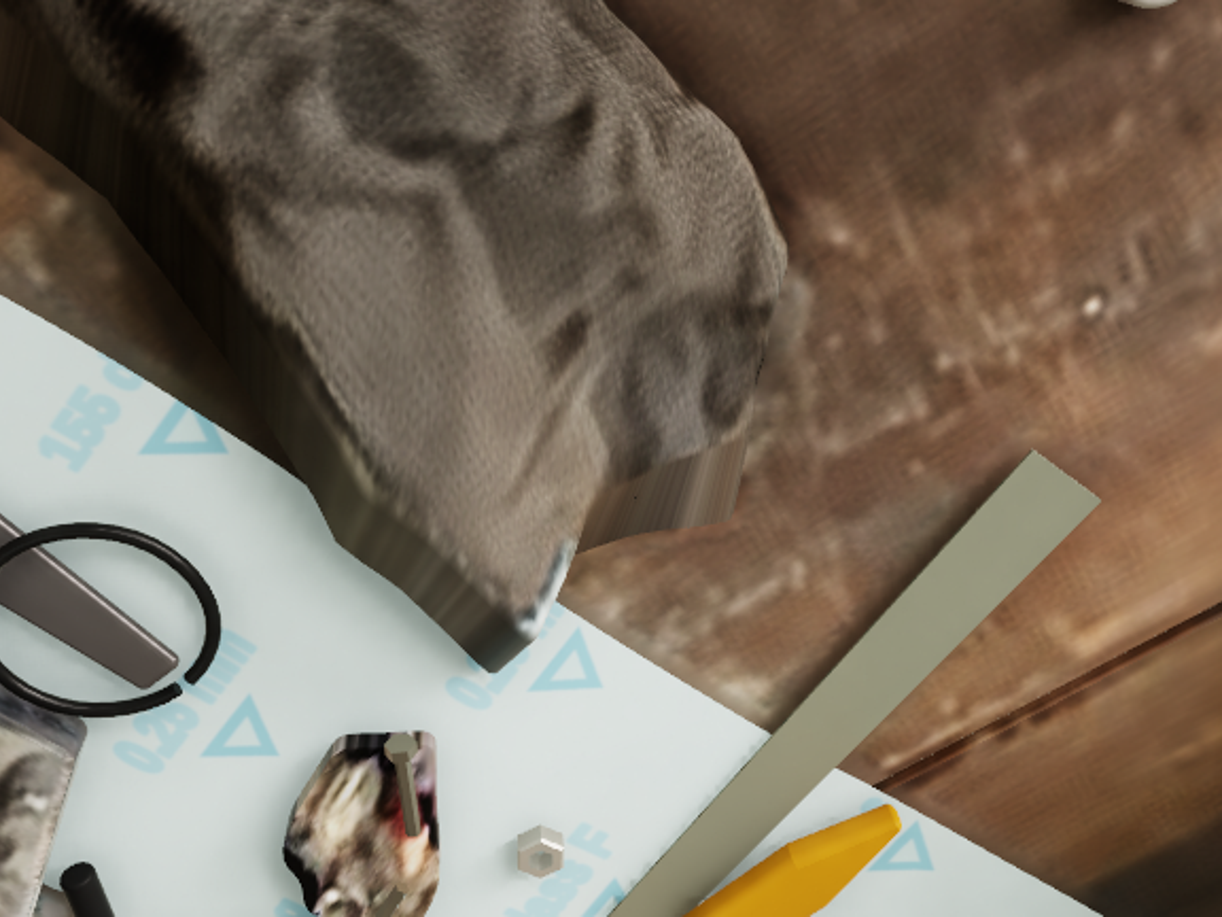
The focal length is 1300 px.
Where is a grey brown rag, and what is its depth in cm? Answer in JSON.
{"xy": [421, 323], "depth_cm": 24.8}
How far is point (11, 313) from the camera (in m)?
0.272
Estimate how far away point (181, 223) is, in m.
0.249
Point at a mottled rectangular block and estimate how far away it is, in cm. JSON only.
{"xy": [3, 767], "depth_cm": 30.4}
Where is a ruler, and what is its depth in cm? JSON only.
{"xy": [1049, 502], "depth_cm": 31.0}
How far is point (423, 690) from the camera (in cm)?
32.1
